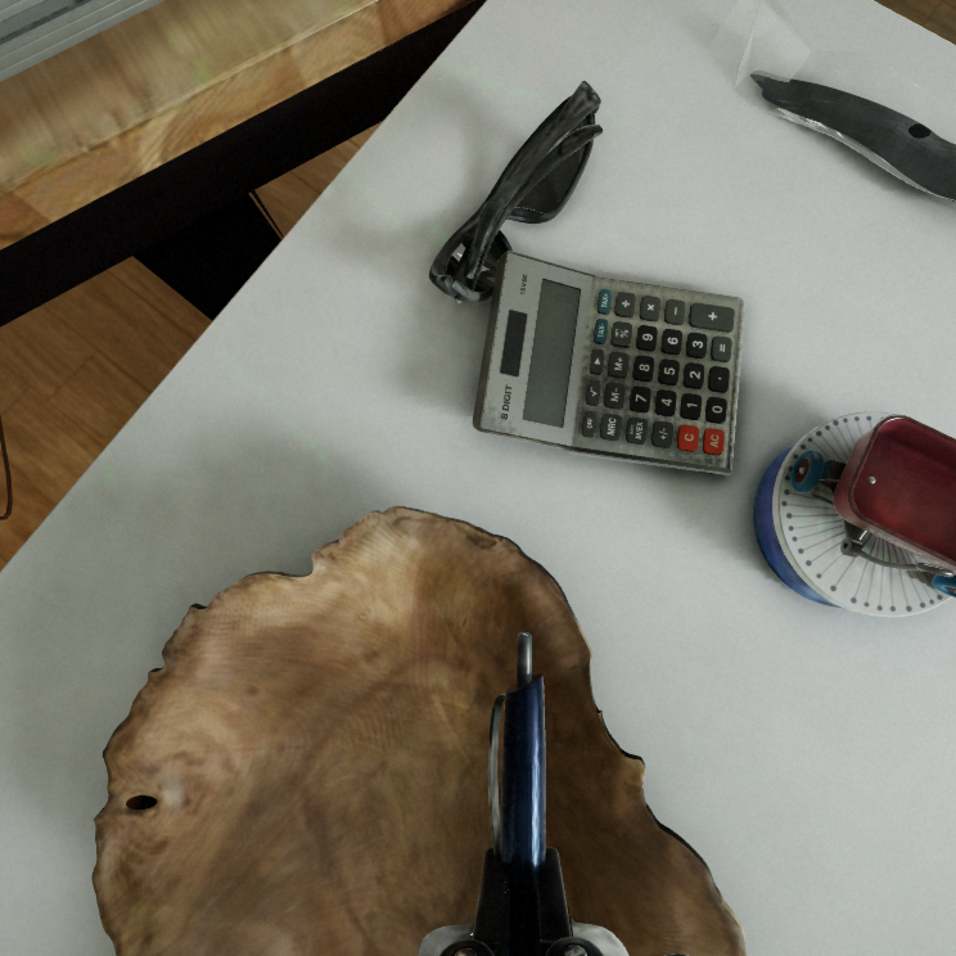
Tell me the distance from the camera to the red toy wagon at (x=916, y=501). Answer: That's 9.0 inches.
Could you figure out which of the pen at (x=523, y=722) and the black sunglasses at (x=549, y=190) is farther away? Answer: I'd go with the black sunglasses.
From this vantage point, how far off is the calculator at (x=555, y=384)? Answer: Somewhere near 10.9 inches.
